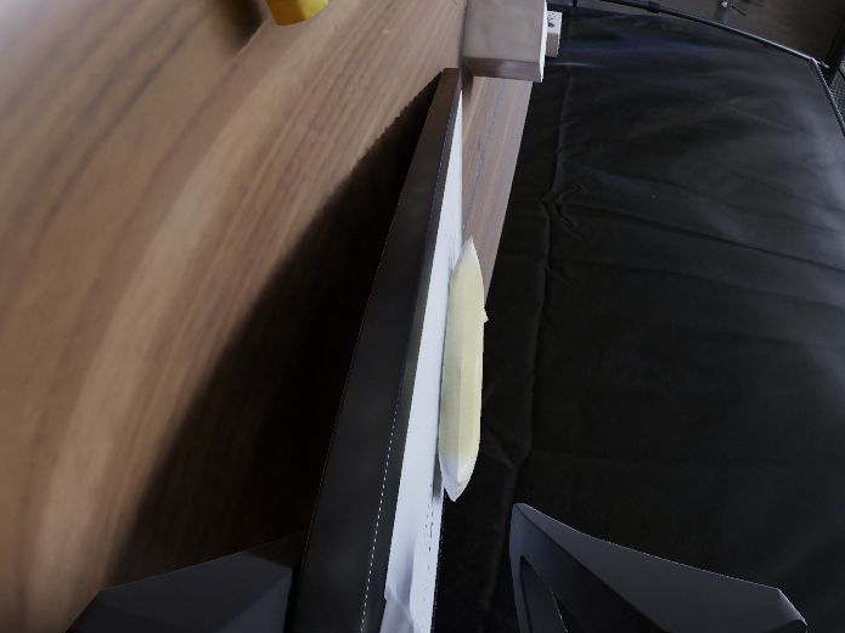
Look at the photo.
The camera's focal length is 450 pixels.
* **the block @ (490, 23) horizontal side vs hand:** Right.
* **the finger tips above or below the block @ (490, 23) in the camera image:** Below.
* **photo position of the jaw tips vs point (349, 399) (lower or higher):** Lower.
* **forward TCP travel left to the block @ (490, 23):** 19.6 centimeters.
